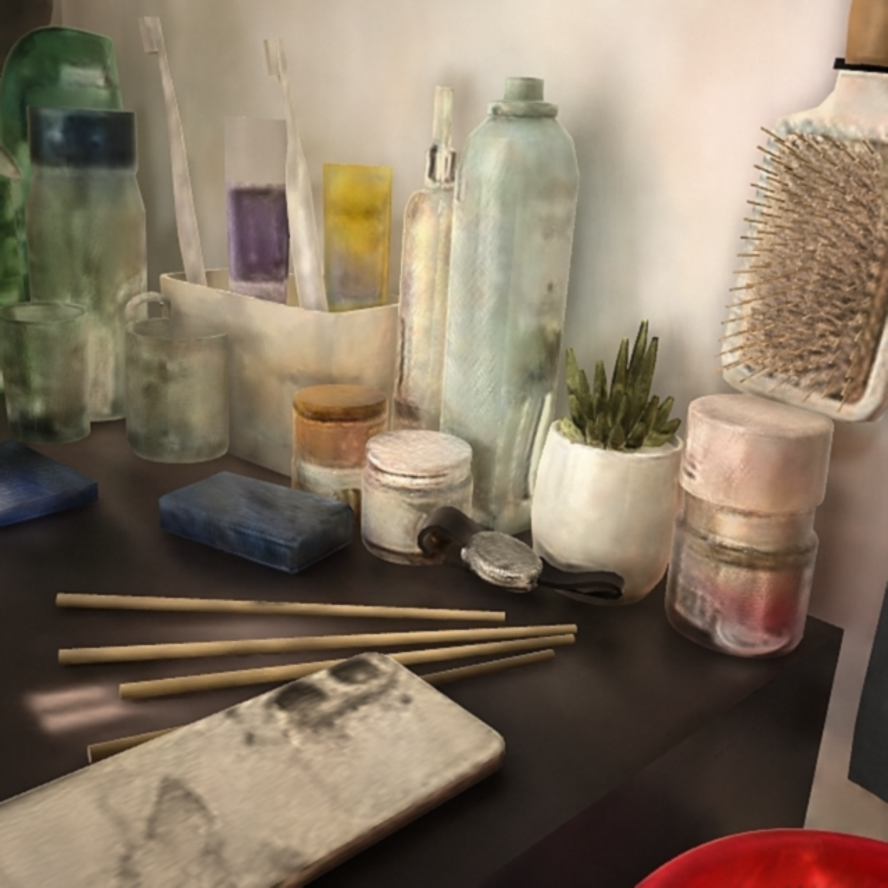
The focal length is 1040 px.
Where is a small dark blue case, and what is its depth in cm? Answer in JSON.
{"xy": [221, 509], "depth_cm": 52.4}
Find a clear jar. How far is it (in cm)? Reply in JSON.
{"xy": [748, 566], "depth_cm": 44.4}
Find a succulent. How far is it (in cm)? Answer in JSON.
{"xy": [622, 440], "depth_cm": 46.5}
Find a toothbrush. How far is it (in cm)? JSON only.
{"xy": [312, 282], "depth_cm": 59.4}
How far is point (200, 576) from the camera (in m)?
0.499
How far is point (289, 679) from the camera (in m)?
0.415
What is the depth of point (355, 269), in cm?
61.9
